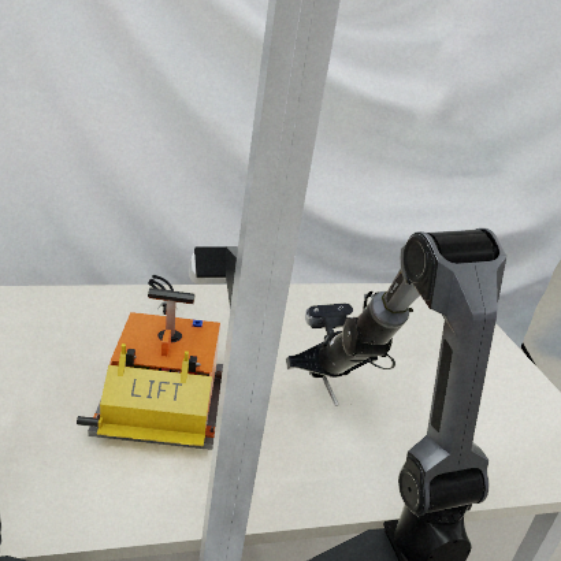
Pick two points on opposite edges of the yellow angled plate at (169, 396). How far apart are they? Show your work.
Actual span ≈ 16.6 cm
Edges: (104, 388), (209, 401)
Span in pixels = √((209 - 104)² + (401 - 388)²) = 106 px
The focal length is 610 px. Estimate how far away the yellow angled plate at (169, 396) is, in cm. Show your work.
Distance from the camera = focal length · actual span / span in pixels = 610 · 16.6 / 106 = 95.5 cm
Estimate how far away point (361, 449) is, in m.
1.017
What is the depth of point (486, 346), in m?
0.668
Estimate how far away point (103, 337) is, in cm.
120.8
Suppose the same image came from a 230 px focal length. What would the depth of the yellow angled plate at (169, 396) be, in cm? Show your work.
Distance from the camera = focal length · actual span / span in pixels = 230 · 16.6 / 106 = 36.0 cm
